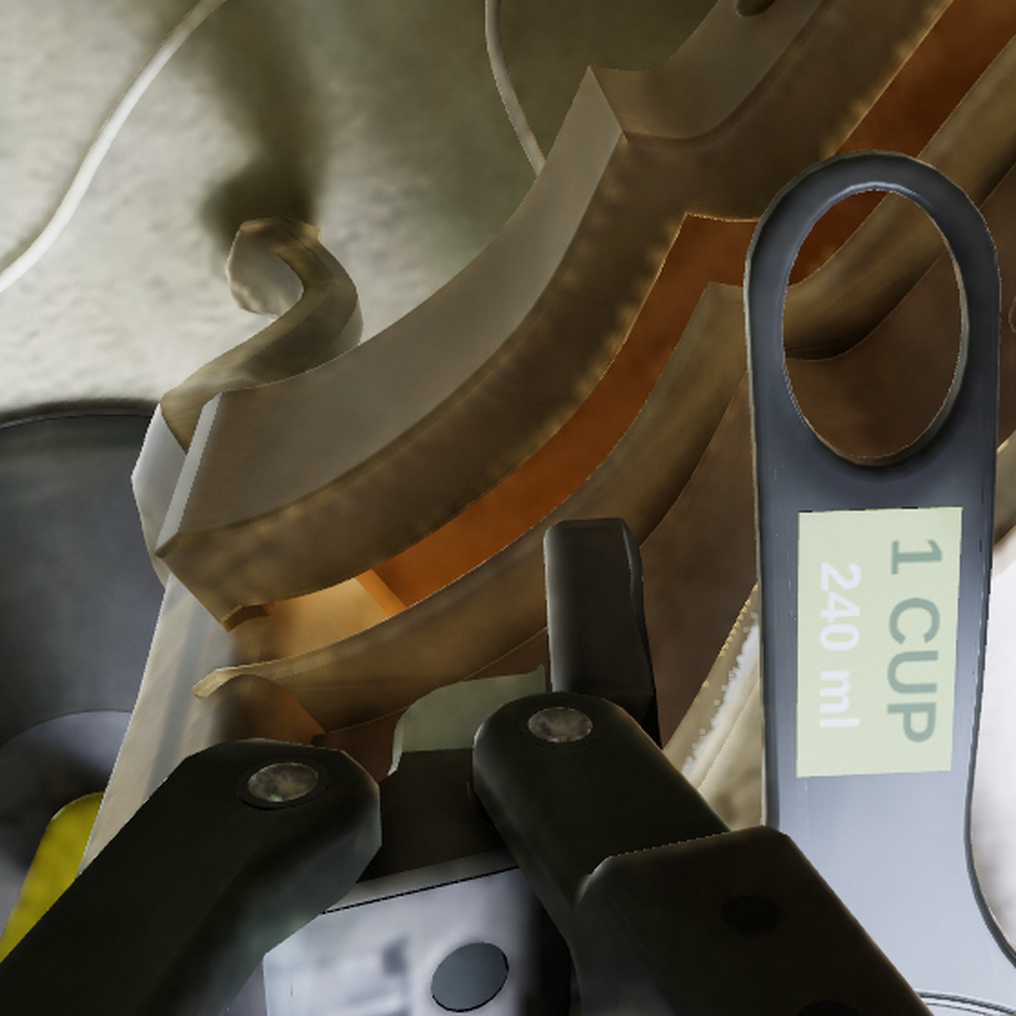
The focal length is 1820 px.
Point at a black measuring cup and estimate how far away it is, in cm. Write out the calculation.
Location: (904, 664)
Opposite edges: (757, 604), (990, 581)
Size in the image = sqrt((990 - 757)^2 + (604 - 581)^2) = 234 px
Actual size: about 2.1 cm
Depth = focal length * actual size / size in the image = 1820 * 2.1 / 234 = 16.3 cm
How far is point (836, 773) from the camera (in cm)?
17.0
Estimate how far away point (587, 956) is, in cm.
10.2
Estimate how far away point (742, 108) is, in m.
0.328
